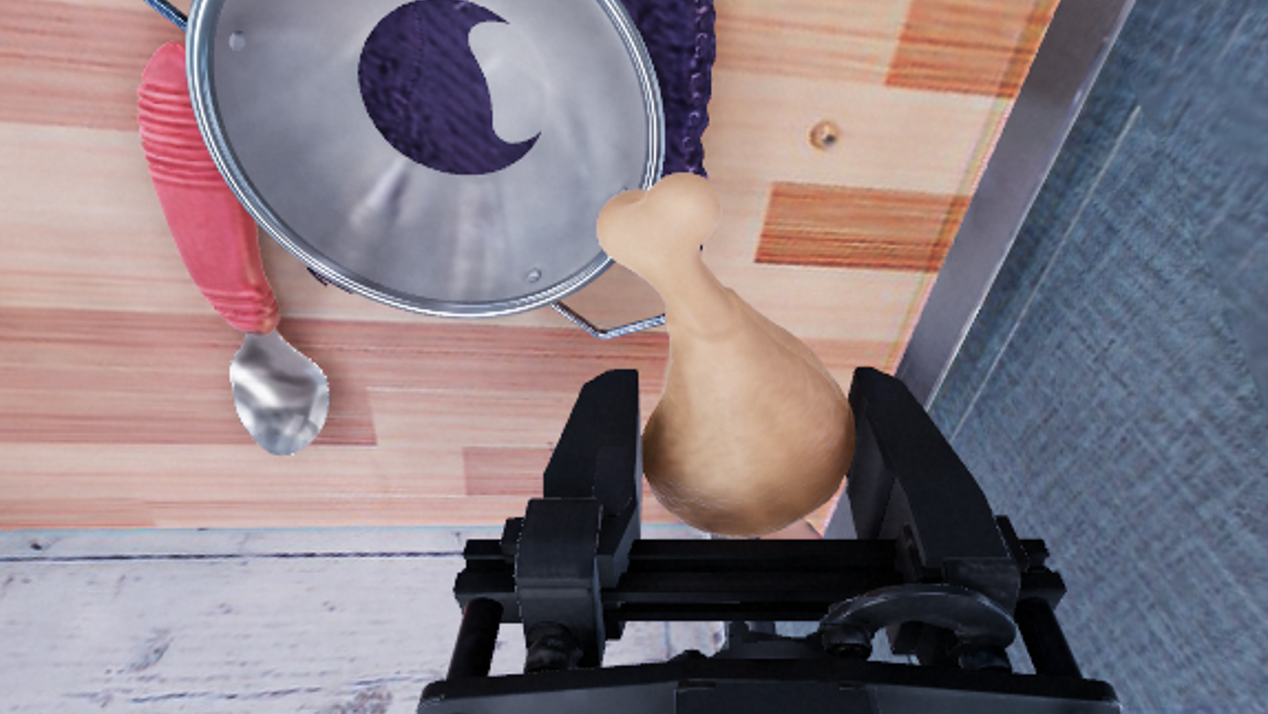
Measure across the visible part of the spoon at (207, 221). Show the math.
Physical span ≈ 12.5 cm
Edges: (143, 72), (304, 447)
Span in pixels = √((304 - 143)² + (447 - 72)²) = 408 px
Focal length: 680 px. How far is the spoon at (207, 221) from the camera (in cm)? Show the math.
Depth = focal length · physical span / span in pixels = 680 · 12.5 / 408 = 20.8 cm
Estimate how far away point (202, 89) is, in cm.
13.4
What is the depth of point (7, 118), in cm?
17.1
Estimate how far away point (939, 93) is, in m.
0.20
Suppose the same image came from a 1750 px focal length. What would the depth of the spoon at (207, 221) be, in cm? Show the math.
Depth = focal length · physical span / span in pixels = 1750 · 12.5 / 408 = 53.6 cm
